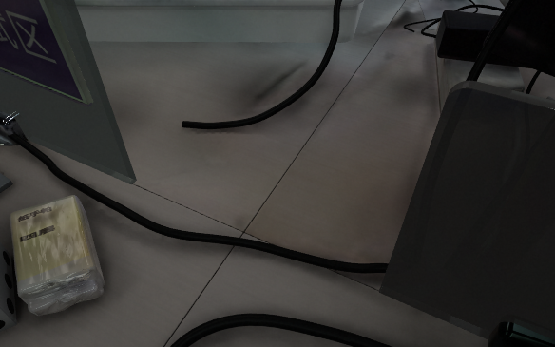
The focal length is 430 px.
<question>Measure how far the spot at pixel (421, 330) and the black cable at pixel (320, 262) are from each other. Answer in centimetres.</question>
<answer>7.3</answer>
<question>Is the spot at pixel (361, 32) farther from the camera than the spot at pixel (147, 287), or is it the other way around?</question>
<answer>spot at pixel (361, 32)</answer>
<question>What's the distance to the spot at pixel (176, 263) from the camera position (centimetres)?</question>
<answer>29.7</answer>
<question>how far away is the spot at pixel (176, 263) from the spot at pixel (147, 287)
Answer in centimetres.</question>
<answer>2.4</answer>
